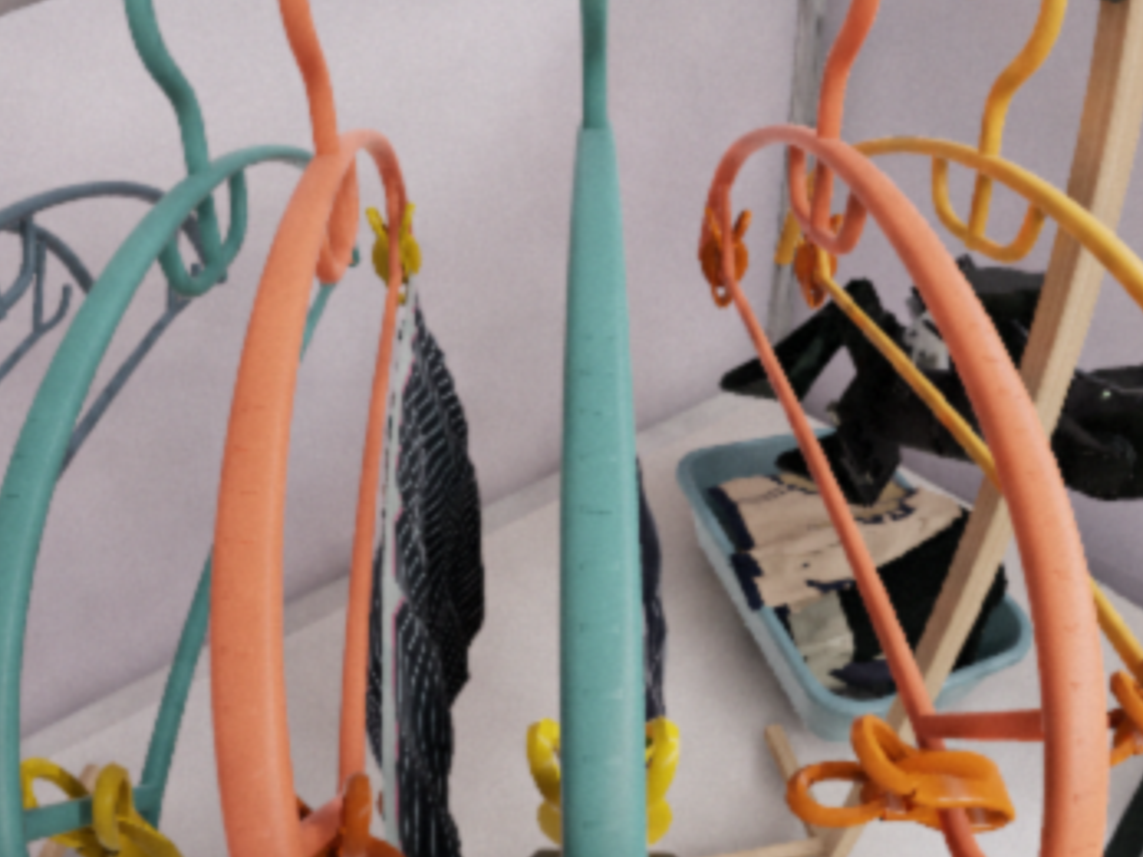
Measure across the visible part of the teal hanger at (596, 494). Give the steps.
True span ≈ 1.0 cm
Edges: (559, 494), (638, 494)
Span in pixels = 638 − 559 = 79 px
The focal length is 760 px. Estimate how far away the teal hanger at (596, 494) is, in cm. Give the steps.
Distance from the camera = focal length × true span / span in pixels = 760 × 1.0 / 79 = 9.6 cm
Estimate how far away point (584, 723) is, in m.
0.085
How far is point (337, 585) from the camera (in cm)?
74.6
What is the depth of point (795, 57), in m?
0.812
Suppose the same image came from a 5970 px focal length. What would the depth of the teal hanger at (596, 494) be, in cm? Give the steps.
Distance from the camera = focal length × true span / span in pixels = 5970 × 1.0 / 79 = 75.6 cm
